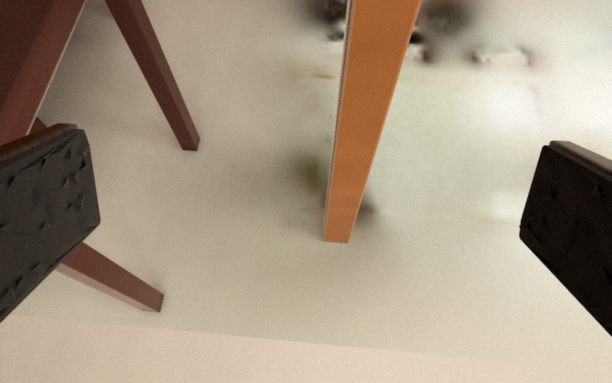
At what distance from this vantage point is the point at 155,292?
66.4 centimetres

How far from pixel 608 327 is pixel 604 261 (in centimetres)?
1.0

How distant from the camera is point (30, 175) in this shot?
0.07m

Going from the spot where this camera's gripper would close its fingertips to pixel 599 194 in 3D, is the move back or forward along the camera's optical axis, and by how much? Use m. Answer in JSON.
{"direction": "back", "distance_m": 0.022}

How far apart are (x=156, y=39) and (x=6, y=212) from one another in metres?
0.59

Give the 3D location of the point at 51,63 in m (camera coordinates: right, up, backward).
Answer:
(-0.219, 0.110, -0.358)

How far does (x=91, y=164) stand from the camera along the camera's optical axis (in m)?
0.09

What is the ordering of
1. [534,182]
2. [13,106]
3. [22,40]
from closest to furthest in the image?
[534,182], [13,106], [22,40]

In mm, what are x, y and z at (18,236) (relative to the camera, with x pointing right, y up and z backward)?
(-47, -7, -68)

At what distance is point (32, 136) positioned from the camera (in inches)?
3.05

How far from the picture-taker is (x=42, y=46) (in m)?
0.35

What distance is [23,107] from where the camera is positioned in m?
0.33

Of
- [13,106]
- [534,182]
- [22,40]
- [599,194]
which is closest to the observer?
[599,194]

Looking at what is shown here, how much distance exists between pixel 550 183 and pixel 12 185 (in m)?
0.10

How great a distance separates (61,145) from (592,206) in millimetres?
96

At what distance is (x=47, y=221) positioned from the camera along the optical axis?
75 mm

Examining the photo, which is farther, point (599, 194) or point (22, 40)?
point (22, 40)

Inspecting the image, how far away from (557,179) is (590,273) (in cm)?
2.0

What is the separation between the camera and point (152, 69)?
61.1 centimetres

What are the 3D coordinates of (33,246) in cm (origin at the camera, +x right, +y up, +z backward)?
(-4.7, -0.9, -7.1)

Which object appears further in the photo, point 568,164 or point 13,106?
point 13,106

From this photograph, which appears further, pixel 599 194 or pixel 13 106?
pixel 13 106

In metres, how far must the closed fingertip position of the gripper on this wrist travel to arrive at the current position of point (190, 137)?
0.73

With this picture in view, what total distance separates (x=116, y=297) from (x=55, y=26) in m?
0.37

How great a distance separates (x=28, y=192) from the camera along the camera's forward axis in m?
0.07

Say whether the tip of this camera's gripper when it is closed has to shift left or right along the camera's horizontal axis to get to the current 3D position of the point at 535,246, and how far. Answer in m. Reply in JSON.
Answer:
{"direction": "right", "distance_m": 0.047}

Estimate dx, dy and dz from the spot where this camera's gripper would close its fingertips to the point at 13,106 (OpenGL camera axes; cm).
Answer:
(-22.7, 6.4, -23.0)
